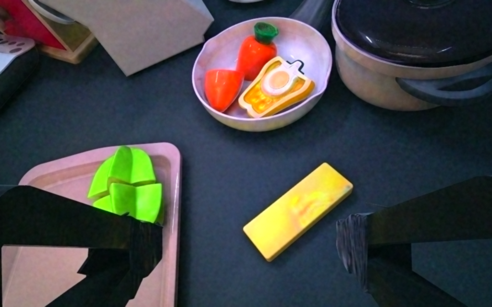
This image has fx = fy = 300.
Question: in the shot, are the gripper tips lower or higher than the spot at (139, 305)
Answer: higher

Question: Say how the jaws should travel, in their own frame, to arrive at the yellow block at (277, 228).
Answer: 2 cm right, then 2 cm down, then 7 cm forward

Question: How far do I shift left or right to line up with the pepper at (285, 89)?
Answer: 3 cm right

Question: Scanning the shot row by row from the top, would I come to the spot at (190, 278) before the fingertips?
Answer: no

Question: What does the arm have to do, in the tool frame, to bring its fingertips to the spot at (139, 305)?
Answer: 7 cm left, then 7 cm down, then 7 cm forward

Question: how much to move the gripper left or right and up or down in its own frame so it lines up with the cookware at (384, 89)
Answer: 10 cm right, then 7 cm up

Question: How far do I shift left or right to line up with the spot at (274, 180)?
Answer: 2 cm right

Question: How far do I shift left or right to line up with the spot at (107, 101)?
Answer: 14 cm left

